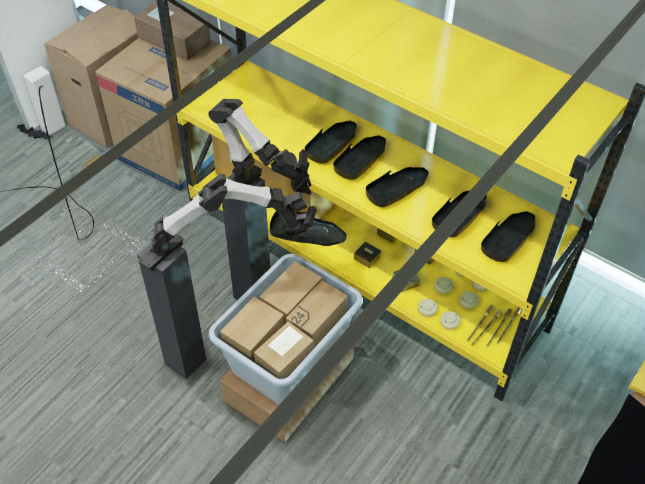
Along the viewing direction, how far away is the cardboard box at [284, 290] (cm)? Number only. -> 363
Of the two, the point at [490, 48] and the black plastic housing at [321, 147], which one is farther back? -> black plastic housing at [321, 147]
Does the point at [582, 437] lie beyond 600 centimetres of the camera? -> no
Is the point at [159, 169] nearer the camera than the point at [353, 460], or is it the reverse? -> point at [353, 460]
